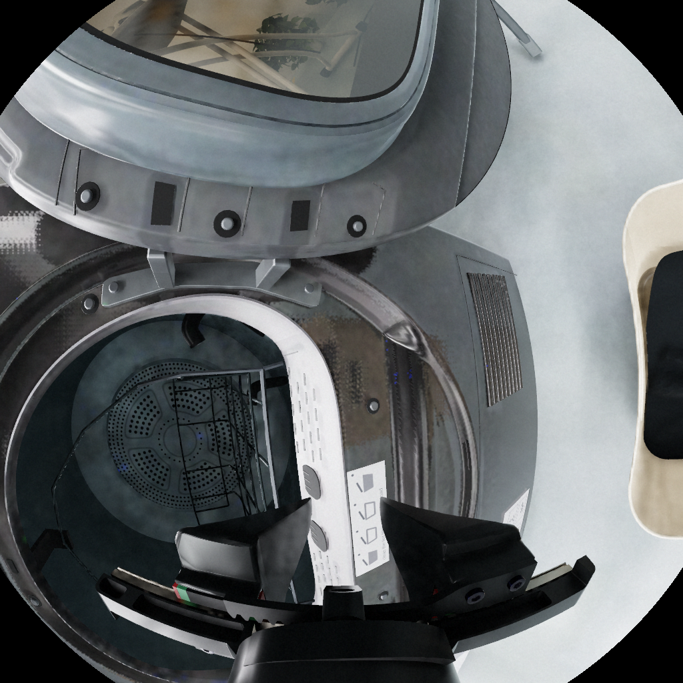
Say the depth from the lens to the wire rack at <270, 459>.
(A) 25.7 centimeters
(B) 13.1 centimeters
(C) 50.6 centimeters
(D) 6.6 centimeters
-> A
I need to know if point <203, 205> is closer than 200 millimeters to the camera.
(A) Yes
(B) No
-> A
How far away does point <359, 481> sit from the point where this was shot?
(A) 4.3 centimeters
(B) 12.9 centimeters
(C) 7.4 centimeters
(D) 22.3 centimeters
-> D
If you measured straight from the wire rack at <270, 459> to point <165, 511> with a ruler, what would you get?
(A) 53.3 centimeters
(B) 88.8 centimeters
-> A
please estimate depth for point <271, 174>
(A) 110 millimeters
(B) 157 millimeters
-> A
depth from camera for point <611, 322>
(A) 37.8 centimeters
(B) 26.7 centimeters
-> B
